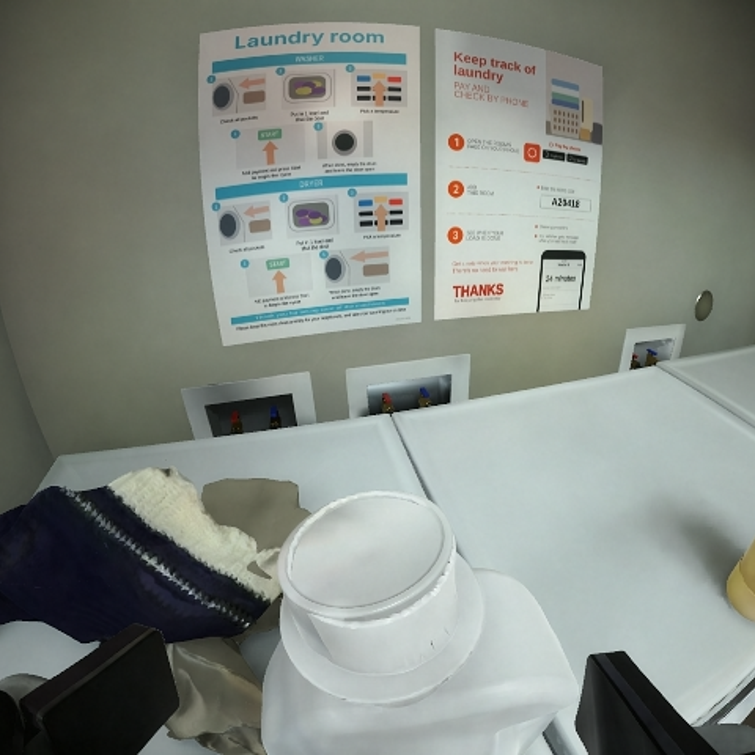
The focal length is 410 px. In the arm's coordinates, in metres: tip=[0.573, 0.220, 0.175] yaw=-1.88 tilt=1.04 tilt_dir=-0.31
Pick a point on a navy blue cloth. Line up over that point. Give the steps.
Navy blue cloth: pixel (52, 557)
Where the gripper would land: (393, 747)
Offset right in the picture ≈ -0.351 m
Offset up in the picture ≈ 0.119 m
Picture right, in the arm's axes = (cos(yaw), sin(yaw)) = (cos(-1.88), sin(-1.88)) = (-0.304, -0.953)
Picture up, in the arm's axes = (-sin(yaw), cos(yaw)) = (0.953, -0.304)
Move = offset right × picture right + offset up × picture up = -0.351 × (-0.304, -0.953) + 0.119 × (0.953, -0.304) = (0.220, 0.298) m
Target = tip + move = (0.573, 0.220) + (0.220, 0.298) = (0.793, 0.518) m
Length of the move = √(0.220² + 0.298²) = 0.370 m
Lined up before the move (within 0.02 m)? 0.370 ≥ 0.02, so no
